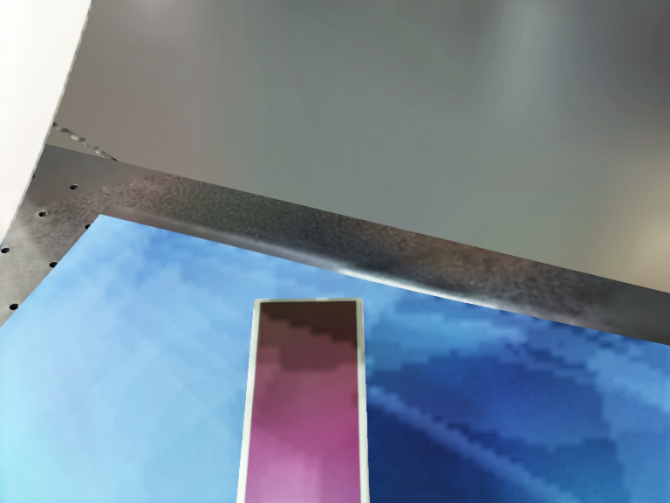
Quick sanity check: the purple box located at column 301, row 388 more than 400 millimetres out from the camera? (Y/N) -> N
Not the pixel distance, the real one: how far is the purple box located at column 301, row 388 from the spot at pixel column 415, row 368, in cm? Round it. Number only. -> 9
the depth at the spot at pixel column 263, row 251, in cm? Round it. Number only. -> 38
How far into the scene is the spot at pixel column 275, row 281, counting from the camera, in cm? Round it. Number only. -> 36
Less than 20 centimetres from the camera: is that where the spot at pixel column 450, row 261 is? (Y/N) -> N
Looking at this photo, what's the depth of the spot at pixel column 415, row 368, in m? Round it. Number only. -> 0.32
